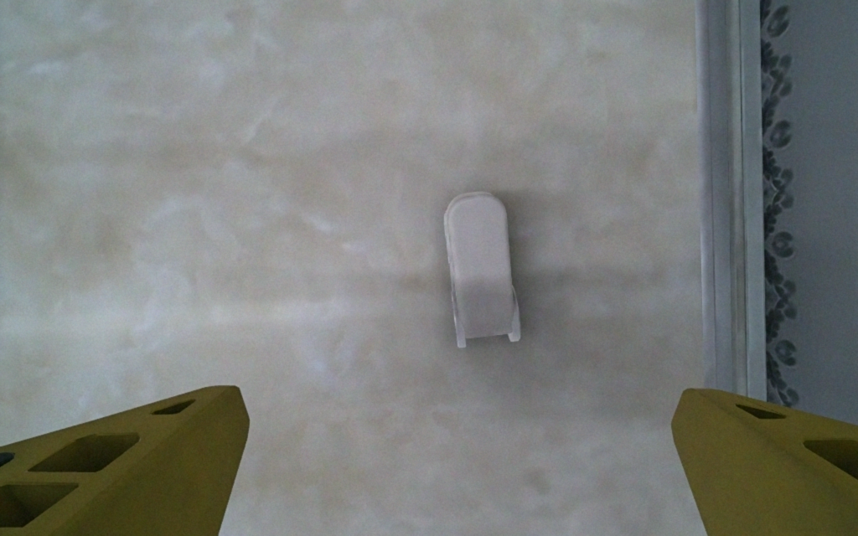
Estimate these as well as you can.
- What distance lies between the small light grey block and the tips of the gripper in m? Digits only.
= 0.086
- Say how far the tool tip is from point <612, 148>. Answer in m. Digits only.
= 0.160
- How far from the tips of my gripper is point <372, 79> in m? Digits only.
= 0.168
- Determine the left-right offset of point <488, 43> from the fingertips. Answer in m. Digits only. Positive means right.
= +0.016
- Is point <488, 43> higher or lower than the gripper's aim point in the wrist camera, and by what distance in m? Digits only. Positive means up.
= +0.062
- Along the gripper's axis, how far is point <488, 43> ahead of the jaws in m? Digits only.
= 0.164
